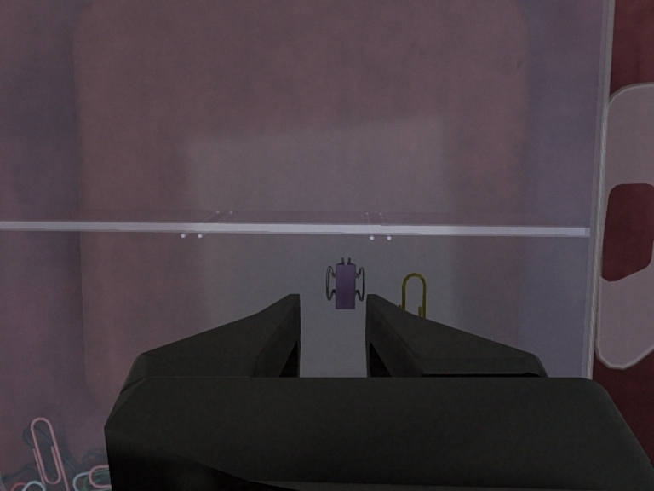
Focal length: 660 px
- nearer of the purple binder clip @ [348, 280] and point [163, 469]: point [163, 469]
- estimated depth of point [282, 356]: 12.8 centimeters
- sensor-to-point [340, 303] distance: 19.4 centimeters
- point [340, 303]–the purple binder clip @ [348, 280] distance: 0.7 centimeters
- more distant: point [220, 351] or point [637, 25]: point [637, 25]
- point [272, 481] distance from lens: 8.2 centimeters
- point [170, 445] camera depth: 8.5 centimeters
